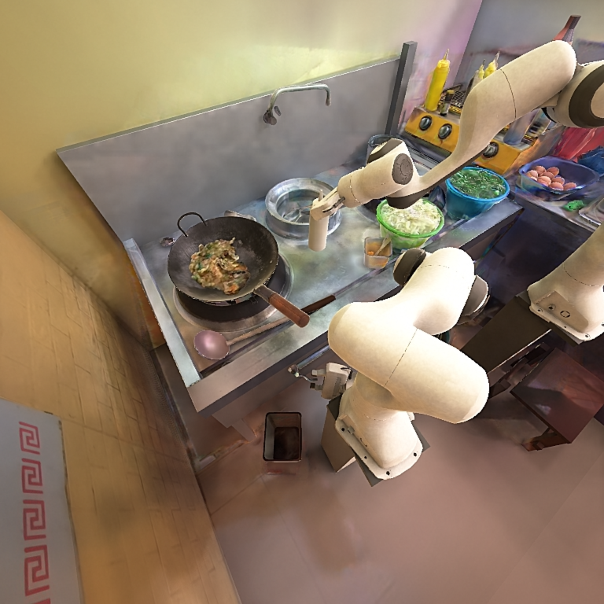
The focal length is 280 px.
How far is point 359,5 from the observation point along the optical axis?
1.024 metres

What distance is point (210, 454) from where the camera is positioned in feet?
4.328

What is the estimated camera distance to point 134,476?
781mm

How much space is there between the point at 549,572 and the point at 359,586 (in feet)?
2.395

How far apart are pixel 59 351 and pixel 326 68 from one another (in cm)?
135.8

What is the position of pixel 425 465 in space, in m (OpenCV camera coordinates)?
(0.569, 0.750, 1.275)

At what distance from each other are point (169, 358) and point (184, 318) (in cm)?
83.5

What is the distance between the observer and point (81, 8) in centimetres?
67.5

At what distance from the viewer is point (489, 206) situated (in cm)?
110.0

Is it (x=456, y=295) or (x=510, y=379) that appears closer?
(x=456, y=295)

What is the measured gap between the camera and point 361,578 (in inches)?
41.91

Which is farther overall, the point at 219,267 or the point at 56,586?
the point at 219,267

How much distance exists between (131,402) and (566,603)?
69.19 inches

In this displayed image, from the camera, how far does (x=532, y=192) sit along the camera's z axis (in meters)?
1.138

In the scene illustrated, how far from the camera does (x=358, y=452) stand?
66.2 cm

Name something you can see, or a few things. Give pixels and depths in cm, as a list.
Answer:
- floor bin [288,448]: 132.3 cm
- metal tap [268,116]: 103.5 cm
- low wooden stool [567,394]: 119.1 cm
- black wok [263,243]: 99.1 cm

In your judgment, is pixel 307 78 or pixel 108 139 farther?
pixel 307 78

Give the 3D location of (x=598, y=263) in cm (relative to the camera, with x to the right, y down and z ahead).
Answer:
(77.4, -10.2, 72.4)
